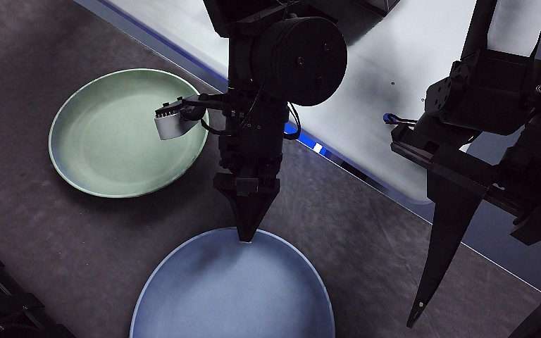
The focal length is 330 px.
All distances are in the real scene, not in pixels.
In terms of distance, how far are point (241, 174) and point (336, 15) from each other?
1.405 feet

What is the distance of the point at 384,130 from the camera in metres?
0.466

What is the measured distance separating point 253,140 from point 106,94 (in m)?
0.282

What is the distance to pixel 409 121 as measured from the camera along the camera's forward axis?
1.535ft

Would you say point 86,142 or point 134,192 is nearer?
point 134,192

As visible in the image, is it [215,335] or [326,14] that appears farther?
[326,14]

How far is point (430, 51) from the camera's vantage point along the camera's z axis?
54.0 centimetres

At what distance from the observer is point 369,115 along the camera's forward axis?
47.7cm

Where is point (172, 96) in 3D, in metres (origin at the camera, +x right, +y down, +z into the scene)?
(-0.140, -0.104, 0.475)

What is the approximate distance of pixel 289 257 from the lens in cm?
36.7

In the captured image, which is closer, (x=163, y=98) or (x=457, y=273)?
(x=457, y=273)

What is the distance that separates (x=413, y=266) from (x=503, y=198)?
0.233 meters

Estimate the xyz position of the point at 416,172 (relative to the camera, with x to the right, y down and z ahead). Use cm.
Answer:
(19.3, 0.4, 43.8)

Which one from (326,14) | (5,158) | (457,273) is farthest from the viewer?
(326,14)

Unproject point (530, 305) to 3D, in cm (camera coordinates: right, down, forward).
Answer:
(28.6, 15.1, 36.6)

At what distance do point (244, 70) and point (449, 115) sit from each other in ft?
0.709

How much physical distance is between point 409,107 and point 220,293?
0.366 m

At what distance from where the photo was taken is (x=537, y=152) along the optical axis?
151 millimetres

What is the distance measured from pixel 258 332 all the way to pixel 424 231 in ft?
0.743

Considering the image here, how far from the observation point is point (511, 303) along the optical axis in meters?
0.367

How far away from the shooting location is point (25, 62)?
498 mm

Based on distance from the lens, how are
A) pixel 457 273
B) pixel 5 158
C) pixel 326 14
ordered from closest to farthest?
pixel 457 273 → pixel 5 158 → pixel 326 14

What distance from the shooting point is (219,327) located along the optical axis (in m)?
0.340
